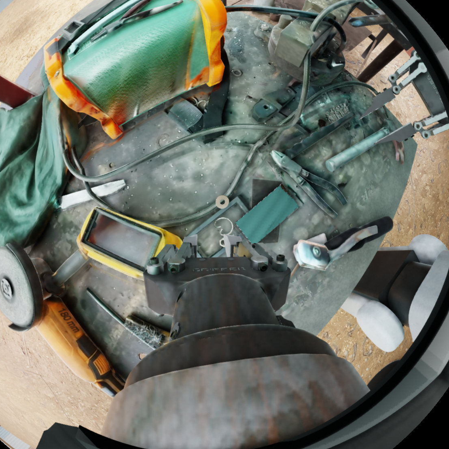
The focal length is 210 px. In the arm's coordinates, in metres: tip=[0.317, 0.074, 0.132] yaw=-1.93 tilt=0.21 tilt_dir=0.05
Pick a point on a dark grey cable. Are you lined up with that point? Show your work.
Dark grey cable: at (65, 155)
Where the gripper would land: (213, 229)
Offset right in the image ≈ -0.258 m
Offset up in the image ≈ 0.134 m
Image right, in the arm's axes = (cos(yaw), sin(yaw)) = (cos(-1.93), sin(-1.93)) = (-0.352, -0.936)
Image up, in the arm's axes = (-sin(yaw), cos(yaw)) = (0.936, -0.352)
Move = offset right × image right + offset up × image up = -0.258 × (-0.352, -0.936) + 0.134 × (0.936, -0.352) = (0.216, 0.194) m
Target = tip + move = (0.317, 0.074) + (0.216, 0.194) = (0.533, 0.268) m
Distance to move = √(0.216² + 0.194²) = 0.290 m
Lined up (within 0.02 m)? 0.290 ≥ 0.02, so no
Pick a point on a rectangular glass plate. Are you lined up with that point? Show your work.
Rectangular glass plate: at (262, 214)
Where the gripper would land: (213, 229)
Offset right in the image ≈ 0.085 m
Offset up in the image ≈ 0.026 m
Image right, in the arm's axes = (cos(yaw), sin(yaw)) = (cos(-1.93), sin(-1.93)) = (-0.352, -0.936)
Image up, in the arm's axes = (-sin(yaw), cos(yaw)) = (0.936, -0.352)
Move = offset right × image right + offset up × image up = 0.085 × (-0.352, -0.936) + 0.026 × (0.936, -0.352) = (-0.006, -0.089) m
Target = tip + move = (0.317, 0.074) + (-0.006, -0.089) = (0.311, -0.015) m
Distance to move = √((-0.006)² + (-0.089)²) = 0.089 m
Lined up (within 0.02 m)? 0.089 ≥ 0.02, so no
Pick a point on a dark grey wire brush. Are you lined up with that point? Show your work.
Dark grey wire brush: at (316, 136)
Where the gripper would land: (213, 229)
Offset right in the image ≈ 0.194 m
Offset up in the image ≈ 0.169 m
Image right, in the arm's axes = (cos(yaw), sin(yaw)) = (cos(-1.93), sin(-1.93)) = (-0.352, -0.936)
Image up, in the arm's axes = (-sin(yaw), cos(yaw)) = (0.936, -0.352)
Move = offset right × image right + offset up × image up = 0.194 × (-0.352, -0.936) + 0.169 × (0.936, -0.352) = (0.090, -0.241) m
Target = tip + move = (0.317, 0.074) + (0.090, -0.241) = (0.407, -0.167) m
Distance to move = √(0.090² + (-0.241)²) = 0.257 m
Lined up (within 0.02 m)? 0.257 ≥ 0.02, so no
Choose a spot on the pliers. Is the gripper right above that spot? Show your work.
Pliers: at (284, 164)
Where the gripper would land: (213, 229)
Offset right in the image ≈ 0.128 m
Offset up in the image ≈ 0.114 m
Image right, in the arm's axes = (cos(yaw), sin(yaw)) = (cos(-1.93), sin(-1.93)) = (-0.352, -0.936)
Image up, in the arm's axes = (-sin(yaw), cos(yaw)) = (0.936, -0.352)
Move = offset right × image right + offset up × image up = 0.128 × (-0.352, -0.936) + 0.114 × (0.936, -0.352) = (0.062, -0.160) m
Target = tip + move = (0.317, 0.074) + (0.062, -0.160) = (0.379, -0.086) m
Distance to move = √(0.062² + (-0.160)²) = 0.172 m
Lined up (within 0.02 m)? 0.172 ≥ 0.02, so no
